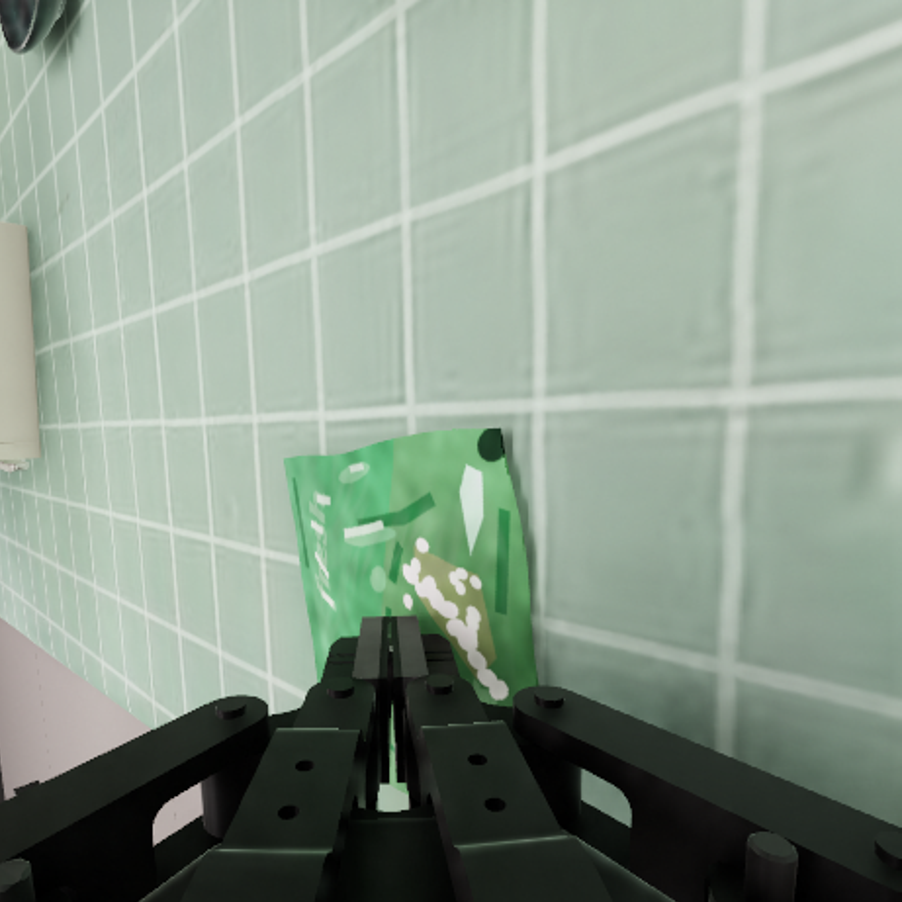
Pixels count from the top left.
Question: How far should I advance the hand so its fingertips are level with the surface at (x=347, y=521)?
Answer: About 3.3 cm

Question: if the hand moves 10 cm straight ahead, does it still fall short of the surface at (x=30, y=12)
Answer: Yes

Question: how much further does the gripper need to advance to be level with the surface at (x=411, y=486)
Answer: About 1.6 cm

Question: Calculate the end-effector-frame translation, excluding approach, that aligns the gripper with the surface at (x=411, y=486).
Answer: 0.6 cm to the right / 4.1 cm up

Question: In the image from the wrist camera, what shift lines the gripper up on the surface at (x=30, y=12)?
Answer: 18.3 cm to the left / 25.8 cm up

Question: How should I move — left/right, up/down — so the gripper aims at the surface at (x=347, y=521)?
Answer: 1.2 cm to the left / 2.9 cm up

